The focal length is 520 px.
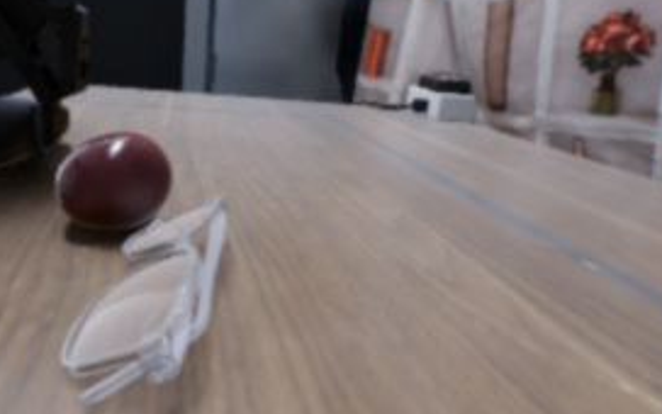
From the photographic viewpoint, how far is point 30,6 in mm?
316

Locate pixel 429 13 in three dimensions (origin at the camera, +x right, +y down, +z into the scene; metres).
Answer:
(0.187, -0.387, 1.071)

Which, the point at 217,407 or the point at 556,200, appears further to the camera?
the point at 556,200

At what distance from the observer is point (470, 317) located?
23.2 cm

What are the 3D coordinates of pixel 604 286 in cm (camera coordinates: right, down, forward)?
(13.7, 4.1, 28.9)

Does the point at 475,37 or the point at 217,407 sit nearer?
the point at 217,407

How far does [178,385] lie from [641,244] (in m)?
0.324

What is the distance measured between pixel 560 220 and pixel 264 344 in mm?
286

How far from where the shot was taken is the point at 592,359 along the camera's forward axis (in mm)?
215

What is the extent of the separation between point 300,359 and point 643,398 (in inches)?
4.63

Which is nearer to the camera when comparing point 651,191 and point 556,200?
point 556,200

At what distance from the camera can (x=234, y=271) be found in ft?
0.788

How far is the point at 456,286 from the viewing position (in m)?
0.262

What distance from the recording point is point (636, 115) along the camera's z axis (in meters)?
0.624

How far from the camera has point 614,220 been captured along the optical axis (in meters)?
0.419

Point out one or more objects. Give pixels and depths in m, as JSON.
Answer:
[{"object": "red ball", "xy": [93, 188], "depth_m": 0.238}, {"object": "clear glasses", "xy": [132, 310], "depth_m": 0.159}, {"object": "white power box", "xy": [453, 101], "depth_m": 0.905}]

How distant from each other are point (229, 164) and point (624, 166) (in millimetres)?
468

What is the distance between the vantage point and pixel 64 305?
0.620ft
